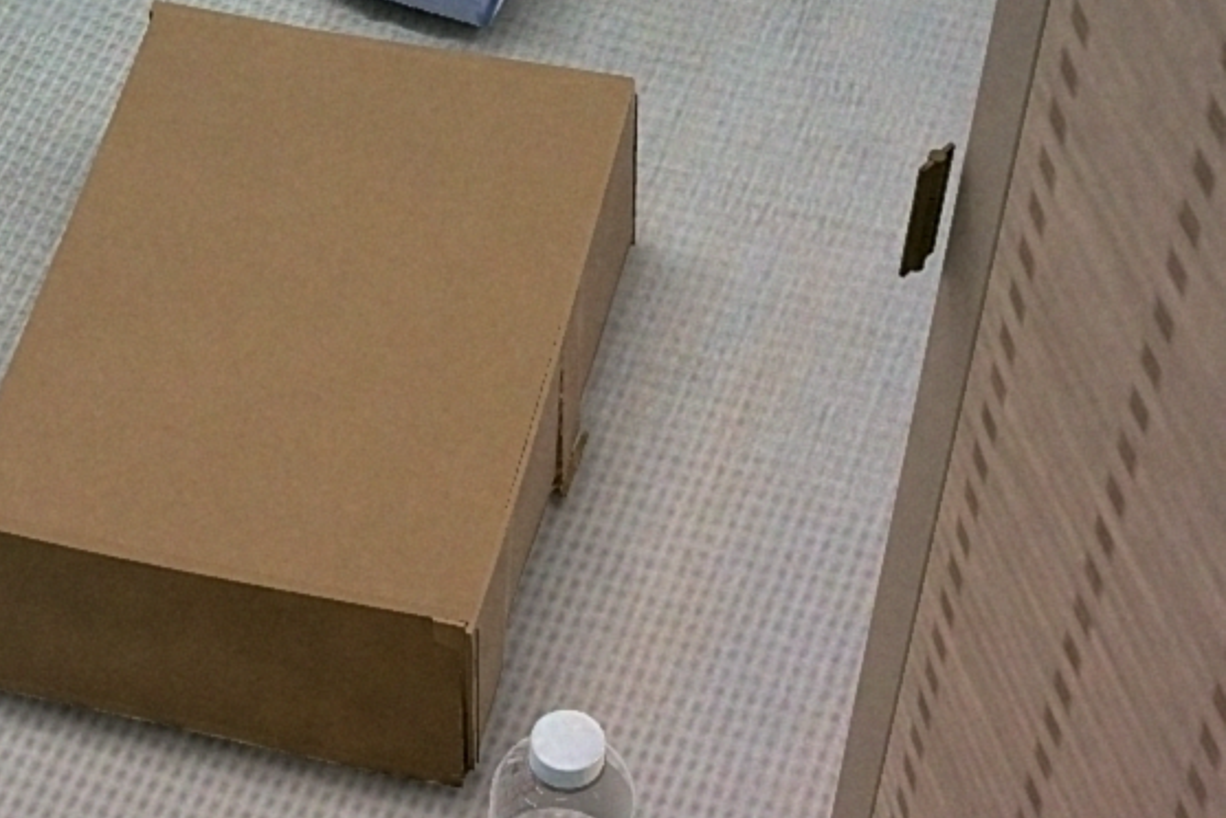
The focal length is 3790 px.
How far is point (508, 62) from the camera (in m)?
1.927
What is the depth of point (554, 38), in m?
2.113
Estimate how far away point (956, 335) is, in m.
1.054
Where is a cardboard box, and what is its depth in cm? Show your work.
Pixel: (218, 427)
Opposite edges: (27, 321), (586, 443)
Span in pixels = sqrt((586 - 27)^2 + (443 - 321)^2) = 572 px
Physical span: about 28.8 cm
Depth = focal length * physical span / span in pixels = 3790 * 28.8 / 572 = 190.8 cm
